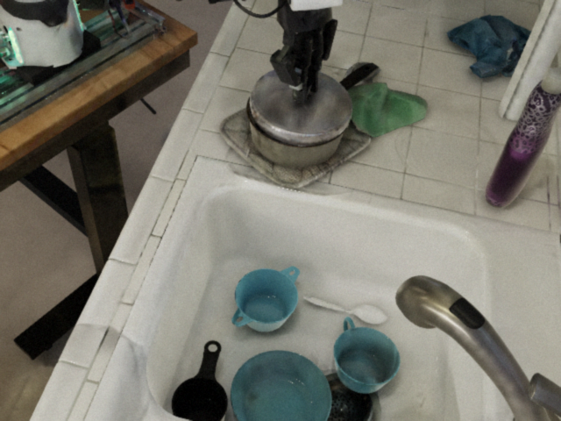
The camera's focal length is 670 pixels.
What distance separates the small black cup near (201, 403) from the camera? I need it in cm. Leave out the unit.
98.7

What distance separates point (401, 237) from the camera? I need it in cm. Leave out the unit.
102.0

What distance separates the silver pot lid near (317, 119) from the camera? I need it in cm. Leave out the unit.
97.8

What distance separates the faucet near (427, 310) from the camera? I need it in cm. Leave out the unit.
66.6

